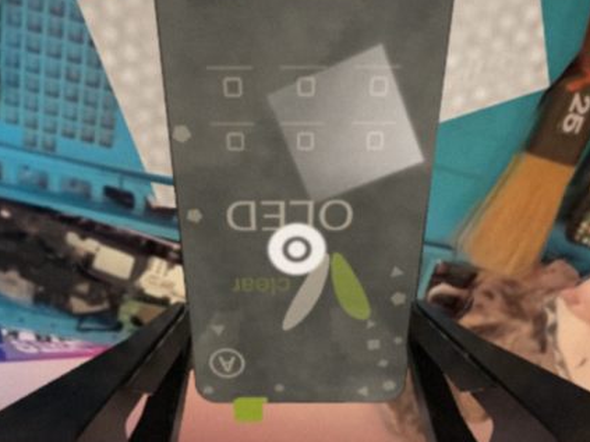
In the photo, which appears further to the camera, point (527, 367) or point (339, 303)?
point (339, 303)

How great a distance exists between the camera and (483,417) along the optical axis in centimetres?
26.1

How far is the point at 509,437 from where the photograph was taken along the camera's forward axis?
0.091 meters

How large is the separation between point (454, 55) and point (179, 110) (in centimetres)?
12.6

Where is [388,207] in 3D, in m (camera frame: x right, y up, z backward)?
(0.027, 0.004, -0.133)

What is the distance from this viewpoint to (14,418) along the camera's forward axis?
3.13 inches

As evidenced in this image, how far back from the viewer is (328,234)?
0.137 m

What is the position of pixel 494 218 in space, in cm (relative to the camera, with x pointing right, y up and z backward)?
(9.3, 0.1, -21.5)

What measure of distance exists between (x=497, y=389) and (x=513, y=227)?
0.140 meters

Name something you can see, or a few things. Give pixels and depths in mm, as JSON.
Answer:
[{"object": "paintbrush", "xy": [504, 234], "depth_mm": 219}]

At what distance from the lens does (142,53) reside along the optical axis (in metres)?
0.183

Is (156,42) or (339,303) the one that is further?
(156,42)

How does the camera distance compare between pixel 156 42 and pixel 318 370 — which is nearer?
pixel 318 370

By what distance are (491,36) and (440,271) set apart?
112mm

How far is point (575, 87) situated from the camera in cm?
19.3

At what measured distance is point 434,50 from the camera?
11.6 centimetres

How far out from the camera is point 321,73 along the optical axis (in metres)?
0.118

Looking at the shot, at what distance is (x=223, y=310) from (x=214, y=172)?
0.047 metres
